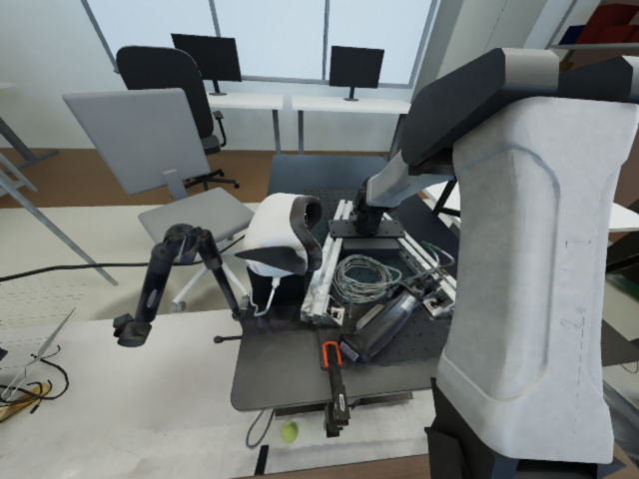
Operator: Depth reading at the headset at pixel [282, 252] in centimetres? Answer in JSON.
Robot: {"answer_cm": 28.0}
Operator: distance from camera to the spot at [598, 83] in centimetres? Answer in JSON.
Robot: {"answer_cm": 10.7}
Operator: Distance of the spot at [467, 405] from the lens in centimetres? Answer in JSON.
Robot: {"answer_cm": 11.7}
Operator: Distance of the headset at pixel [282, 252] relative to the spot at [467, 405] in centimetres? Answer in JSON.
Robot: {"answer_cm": 22.8}
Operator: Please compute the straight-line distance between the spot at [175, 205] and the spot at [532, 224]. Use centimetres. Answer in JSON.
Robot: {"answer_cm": 136.4}
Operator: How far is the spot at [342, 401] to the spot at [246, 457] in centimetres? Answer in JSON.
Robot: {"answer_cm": 83.4}
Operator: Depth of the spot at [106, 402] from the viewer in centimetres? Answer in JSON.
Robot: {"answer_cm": 85.0}
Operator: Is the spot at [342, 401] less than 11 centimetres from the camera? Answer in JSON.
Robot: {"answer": false}
